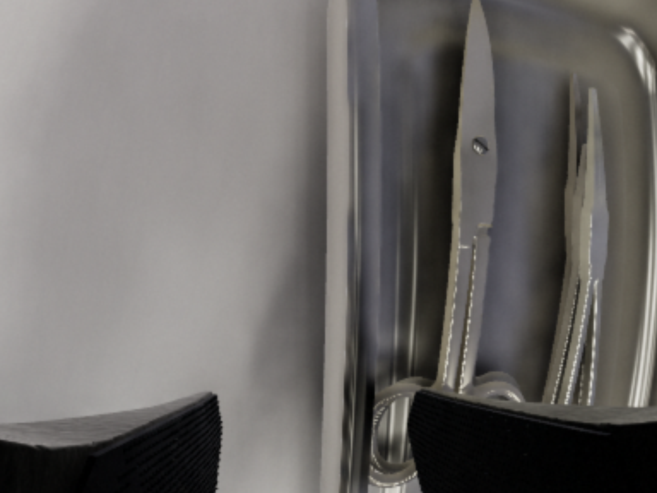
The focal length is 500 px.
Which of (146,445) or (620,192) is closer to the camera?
(146,445)

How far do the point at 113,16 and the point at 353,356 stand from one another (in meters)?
0.100

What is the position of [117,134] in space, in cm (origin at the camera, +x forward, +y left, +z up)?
(11.1, 5.1, 2.7)

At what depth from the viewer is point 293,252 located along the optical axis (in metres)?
0.126

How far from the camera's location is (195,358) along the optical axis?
120mm

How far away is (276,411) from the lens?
0.416 ft

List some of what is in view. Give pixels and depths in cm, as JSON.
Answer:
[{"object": "silver scissors", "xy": [455, 346], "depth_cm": 12.4}]

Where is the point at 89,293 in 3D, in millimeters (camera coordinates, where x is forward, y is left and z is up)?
(111, 58, -12)

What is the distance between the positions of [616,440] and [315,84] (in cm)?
11.0

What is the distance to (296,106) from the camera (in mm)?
124

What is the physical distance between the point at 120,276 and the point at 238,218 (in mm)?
33

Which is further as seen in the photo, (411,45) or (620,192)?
(620,192)

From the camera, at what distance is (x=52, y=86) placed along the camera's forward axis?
105 millimetres

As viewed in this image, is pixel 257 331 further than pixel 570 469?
Yes

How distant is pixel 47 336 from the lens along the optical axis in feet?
0.354

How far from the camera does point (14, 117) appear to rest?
102mm

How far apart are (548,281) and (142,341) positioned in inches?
4.78

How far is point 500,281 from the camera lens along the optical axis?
0.467 feet
